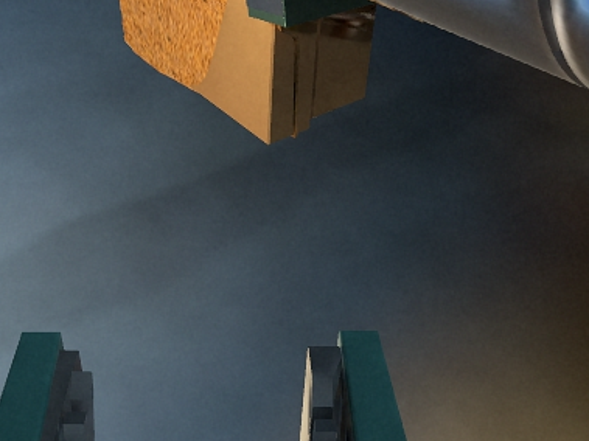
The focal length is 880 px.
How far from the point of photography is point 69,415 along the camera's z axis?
0.082m

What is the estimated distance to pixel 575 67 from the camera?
30.7 centimetres

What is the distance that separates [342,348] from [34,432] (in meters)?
0.032

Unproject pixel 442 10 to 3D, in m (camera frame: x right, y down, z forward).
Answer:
(0.055, -0.078, 0.336)

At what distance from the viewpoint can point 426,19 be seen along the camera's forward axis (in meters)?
0.366

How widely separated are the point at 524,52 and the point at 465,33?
1.25 inches

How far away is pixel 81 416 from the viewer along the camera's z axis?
82 mm

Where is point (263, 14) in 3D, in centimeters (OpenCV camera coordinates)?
(-1.9, -12.4, 53.6)

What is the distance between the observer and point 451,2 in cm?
32.4

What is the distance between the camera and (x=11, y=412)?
0.265ft

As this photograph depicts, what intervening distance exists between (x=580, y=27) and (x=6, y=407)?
0.797 ft

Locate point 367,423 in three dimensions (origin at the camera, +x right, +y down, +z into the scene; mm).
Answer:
(7, 19, 83)

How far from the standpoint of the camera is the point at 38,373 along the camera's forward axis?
0.085m

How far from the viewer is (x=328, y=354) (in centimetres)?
9.0

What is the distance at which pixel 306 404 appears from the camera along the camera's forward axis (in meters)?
0.092
